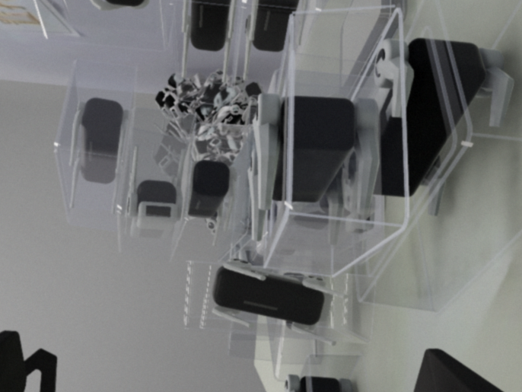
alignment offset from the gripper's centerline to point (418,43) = Right by 9.3 cm; up by 3.1 cm
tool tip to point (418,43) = 21.5 cm
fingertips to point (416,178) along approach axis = 21.3 cm
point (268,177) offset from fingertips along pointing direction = 15.0 cm
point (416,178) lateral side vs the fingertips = Right
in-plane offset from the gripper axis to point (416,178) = Right by 11.1 cm; down by 5.3 cm
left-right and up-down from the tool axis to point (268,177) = Right by 1.7 cm; down by 2.5 cm
